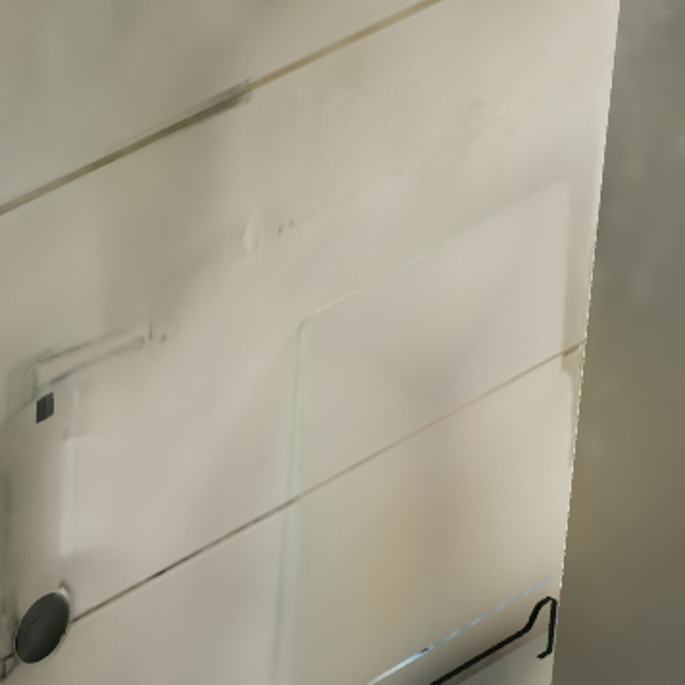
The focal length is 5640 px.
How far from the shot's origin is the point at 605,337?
3.86 m

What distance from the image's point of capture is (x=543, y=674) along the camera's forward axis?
401.7cm

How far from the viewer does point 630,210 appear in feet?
12.46

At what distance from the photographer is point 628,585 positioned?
3933 mm

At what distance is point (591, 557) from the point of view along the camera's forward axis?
3.95 metres

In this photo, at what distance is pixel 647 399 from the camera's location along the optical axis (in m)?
3.85
